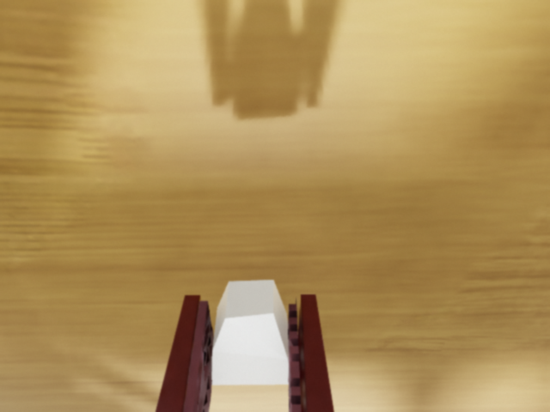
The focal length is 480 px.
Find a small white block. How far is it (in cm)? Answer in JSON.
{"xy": [251, 318], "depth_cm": 11.1}
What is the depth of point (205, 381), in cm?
11.5
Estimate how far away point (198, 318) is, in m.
0.116
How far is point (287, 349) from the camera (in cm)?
12.0
